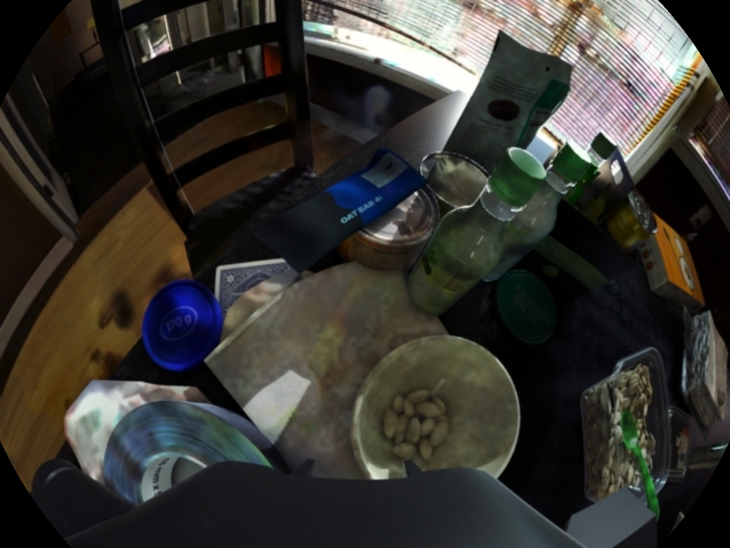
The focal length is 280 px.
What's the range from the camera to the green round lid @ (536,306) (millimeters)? 263 mm
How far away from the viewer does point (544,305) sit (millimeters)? 265 mm
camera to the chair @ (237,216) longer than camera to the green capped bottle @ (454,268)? Yes
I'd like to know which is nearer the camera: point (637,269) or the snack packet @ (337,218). The snack packet @ (337,218)
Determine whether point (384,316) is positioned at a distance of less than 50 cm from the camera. Yes
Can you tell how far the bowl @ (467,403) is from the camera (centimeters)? 19.1 cm
